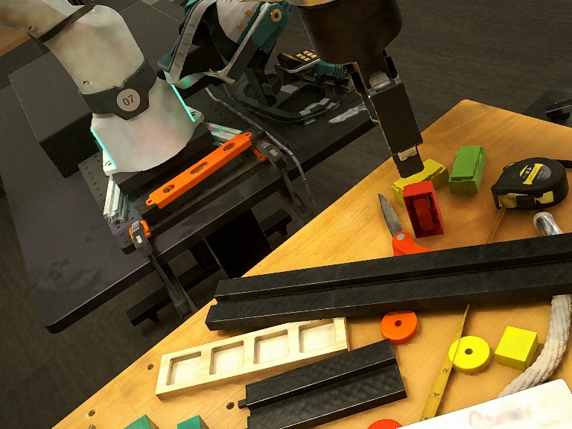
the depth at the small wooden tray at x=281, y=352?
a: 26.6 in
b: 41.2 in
a

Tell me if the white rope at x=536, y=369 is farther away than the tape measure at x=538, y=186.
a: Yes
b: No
b

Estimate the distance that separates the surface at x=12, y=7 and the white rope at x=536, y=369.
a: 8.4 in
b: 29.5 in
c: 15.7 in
b

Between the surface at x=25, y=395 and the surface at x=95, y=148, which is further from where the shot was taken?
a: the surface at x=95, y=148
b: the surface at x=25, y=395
b

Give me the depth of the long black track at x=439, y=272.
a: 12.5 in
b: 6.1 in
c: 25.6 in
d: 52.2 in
c

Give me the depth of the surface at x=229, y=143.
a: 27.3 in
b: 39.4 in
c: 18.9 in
b

